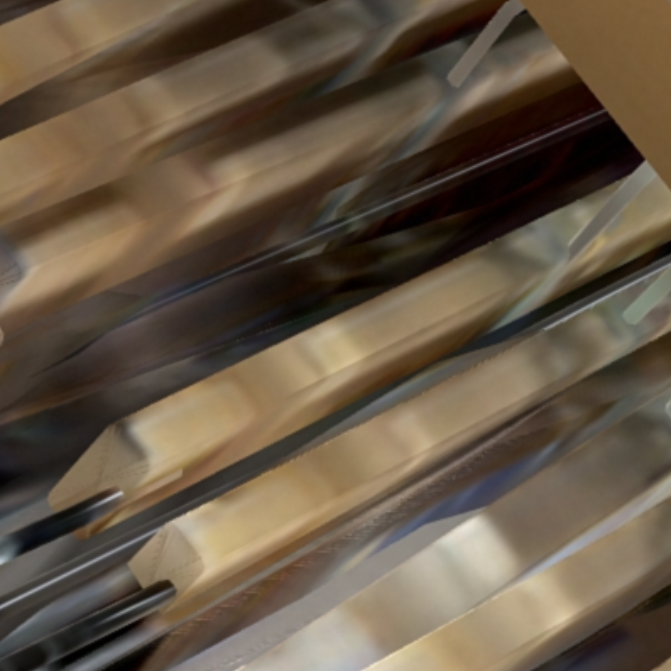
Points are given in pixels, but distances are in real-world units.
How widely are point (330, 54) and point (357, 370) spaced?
0.070 m

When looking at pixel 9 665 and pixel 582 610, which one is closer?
pixel 9 665

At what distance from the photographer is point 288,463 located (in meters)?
0.608

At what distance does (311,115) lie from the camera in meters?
0.661

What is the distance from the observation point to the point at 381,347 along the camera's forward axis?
641mm

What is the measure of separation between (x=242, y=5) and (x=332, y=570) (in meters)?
0.104

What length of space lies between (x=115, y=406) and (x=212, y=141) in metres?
0.046

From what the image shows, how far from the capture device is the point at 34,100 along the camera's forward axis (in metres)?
0.642

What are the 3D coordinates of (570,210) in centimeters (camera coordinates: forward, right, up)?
(69.2, 4.1, 2.2)

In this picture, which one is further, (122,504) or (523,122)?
(523,122)

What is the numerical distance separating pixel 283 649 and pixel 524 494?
6.5 centimetres

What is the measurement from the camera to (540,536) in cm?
63.6

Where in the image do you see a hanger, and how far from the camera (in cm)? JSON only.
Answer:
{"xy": [387, 445], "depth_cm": 62.3}

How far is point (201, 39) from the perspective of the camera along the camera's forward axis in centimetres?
66.5

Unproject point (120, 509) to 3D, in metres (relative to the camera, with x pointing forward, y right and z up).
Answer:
(0.605, -0.033, -0.026)

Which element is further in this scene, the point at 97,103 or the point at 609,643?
the point at 609,643

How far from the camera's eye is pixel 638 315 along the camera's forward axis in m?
0.676

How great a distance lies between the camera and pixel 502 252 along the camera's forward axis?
673 millimetres
